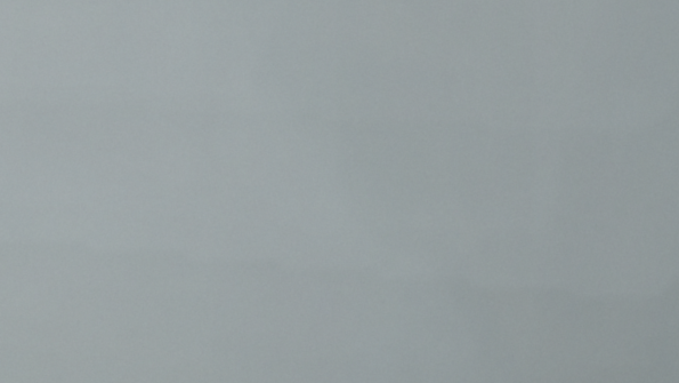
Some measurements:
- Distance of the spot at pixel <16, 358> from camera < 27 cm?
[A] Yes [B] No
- A
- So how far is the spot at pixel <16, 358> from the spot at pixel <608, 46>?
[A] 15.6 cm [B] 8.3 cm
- B
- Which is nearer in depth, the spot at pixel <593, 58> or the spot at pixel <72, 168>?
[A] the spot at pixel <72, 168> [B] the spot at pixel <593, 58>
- B
